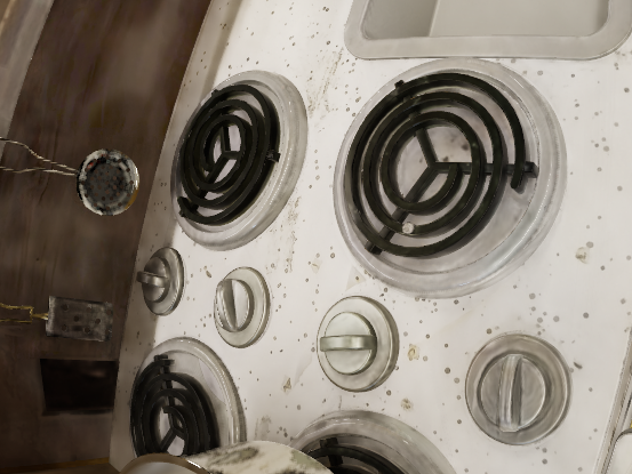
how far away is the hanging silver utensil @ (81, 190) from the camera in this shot Approx. 33.9 cm
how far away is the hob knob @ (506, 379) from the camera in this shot Approx. 21.3 cm
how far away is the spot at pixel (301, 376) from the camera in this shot Approx. 31.0 cm
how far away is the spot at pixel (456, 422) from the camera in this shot Approx. 24.4 cm
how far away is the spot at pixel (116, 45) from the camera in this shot Approx. 39.6 cm
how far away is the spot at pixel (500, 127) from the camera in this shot Approx. 25.3 cm
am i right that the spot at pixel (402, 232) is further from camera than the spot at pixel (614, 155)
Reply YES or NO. YES
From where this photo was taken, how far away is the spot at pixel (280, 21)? Approx. 38.7 cm
